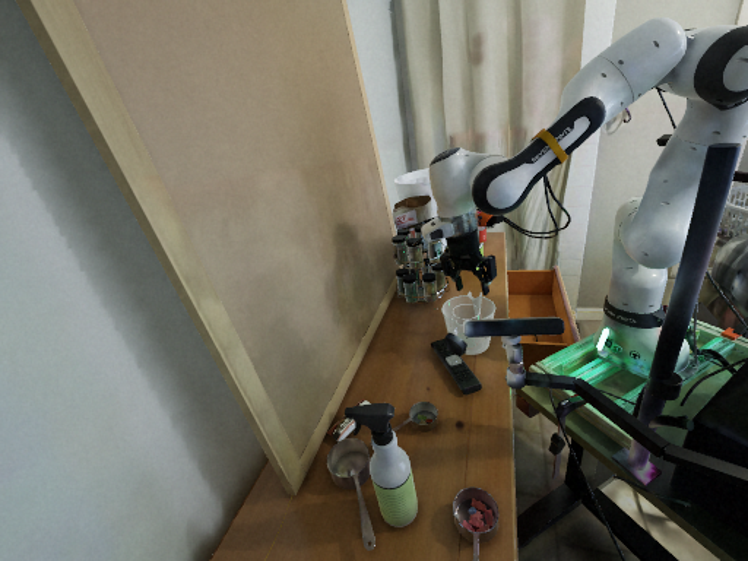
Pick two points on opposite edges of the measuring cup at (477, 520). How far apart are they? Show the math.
True size ≈ 7.5 cm
Edges: (458, 531), (498, 510)
Size in pixels = √((498 - 458)² + (531 - 510)²) = 45 px
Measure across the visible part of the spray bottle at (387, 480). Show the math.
True size ≈ 6.0 cm
Edges: (374, 484), (411, 474)
Size in pixels = √((411 - 374)² + (484 - 474)²) = 38 px
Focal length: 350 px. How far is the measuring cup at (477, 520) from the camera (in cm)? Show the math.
Distance = focal length · true size / size in pixels = 350 · 7.5 / 45 = 58.3 cm
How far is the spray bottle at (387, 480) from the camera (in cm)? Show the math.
Distance = focal length · true size / size in pixels = 350 · 6.0 / 38 = 55.3 cm
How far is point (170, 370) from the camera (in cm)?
57.8
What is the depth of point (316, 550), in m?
0.59
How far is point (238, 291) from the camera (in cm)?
56.4
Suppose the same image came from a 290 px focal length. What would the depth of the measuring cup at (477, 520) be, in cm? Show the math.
Distance = focal length · true size / size in pixels = 290 · 7.5 / 45 = 48.3 cm
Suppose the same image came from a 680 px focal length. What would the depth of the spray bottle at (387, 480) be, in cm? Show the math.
Distance = focal length · true size / size in pixels = 680 · 6.0 / 38 = 107.4 cm
